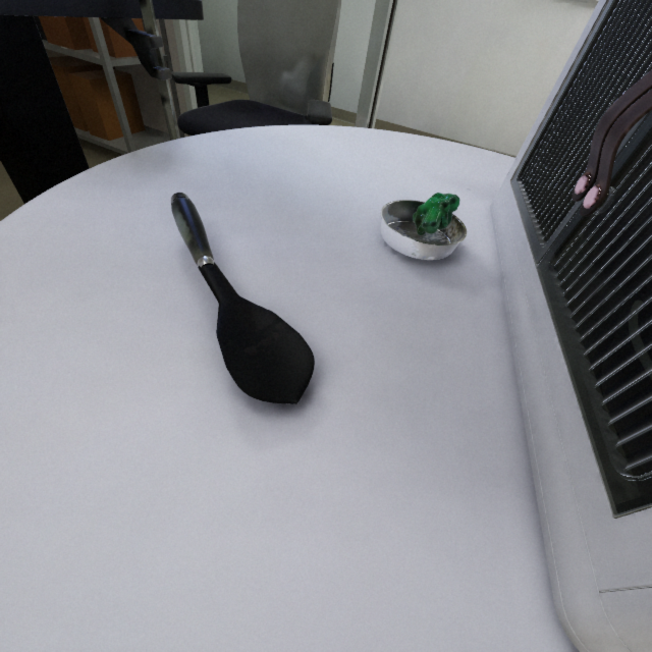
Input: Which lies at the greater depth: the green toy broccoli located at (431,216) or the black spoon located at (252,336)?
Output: green toy broccoli
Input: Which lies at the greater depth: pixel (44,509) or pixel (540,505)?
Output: pixel (540,505)
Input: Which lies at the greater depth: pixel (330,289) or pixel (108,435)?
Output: pixel (330,289)
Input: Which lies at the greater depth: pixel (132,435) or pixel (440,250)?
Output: pixel (440,250)
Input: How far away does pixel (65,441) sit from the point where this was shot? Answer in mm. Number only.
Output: 174
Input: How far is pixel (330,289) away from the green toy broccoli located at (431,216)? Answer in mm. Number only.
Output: 133
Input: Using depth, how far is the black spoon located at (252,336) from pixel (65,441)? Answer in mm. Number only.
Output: 115
